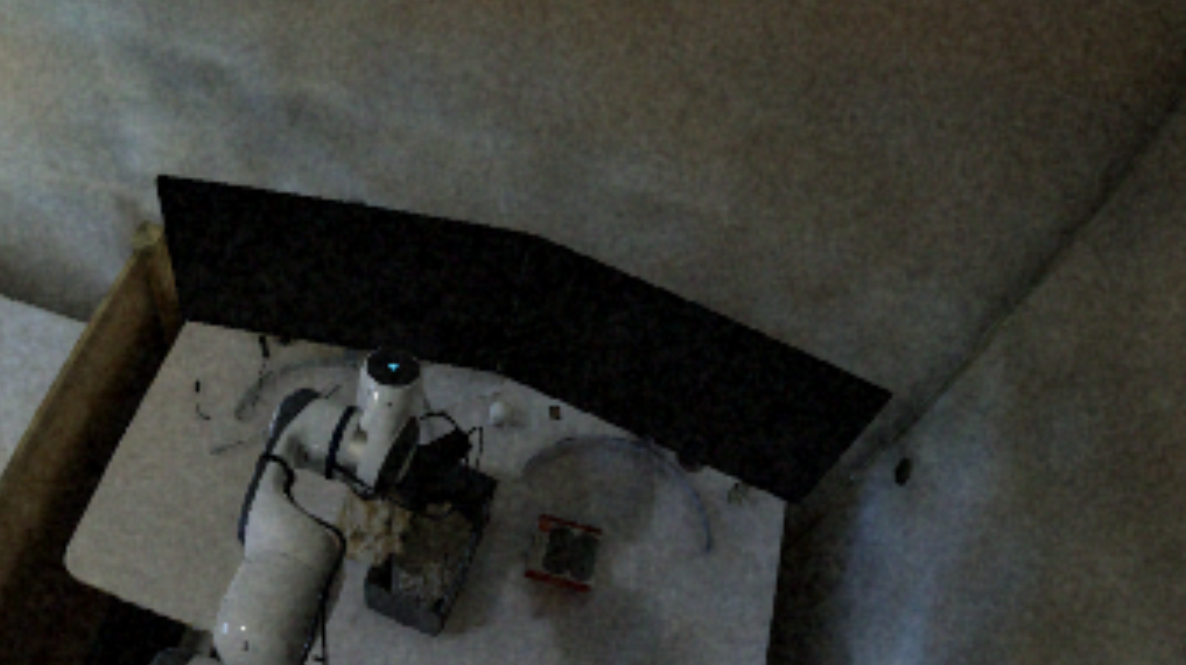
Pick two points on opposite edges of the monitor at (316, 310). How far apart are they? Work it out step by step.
Physical span ≈ 60.6 cm
Endpoints: (178, 292), (506, 335)
Span in pixels = sqrt((506 - 178)^2 + (335 - 292)^2) = 331 px
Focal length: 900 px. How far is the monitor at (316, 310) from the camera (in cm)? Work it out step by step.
Depth = focal length * physical span / span in pixels = 900 * 60.6 / 331 = 164.8 cm
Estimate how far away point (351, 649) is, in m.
1.527
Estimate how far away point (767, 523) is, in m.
1.808
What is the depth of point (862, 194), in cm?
132.0
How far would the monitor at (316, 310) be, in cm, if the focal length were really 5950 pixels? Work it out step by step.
Depth = focal length * physical span / span in pixels = 5950 * 60.6 / 331 = 1089.3 cm
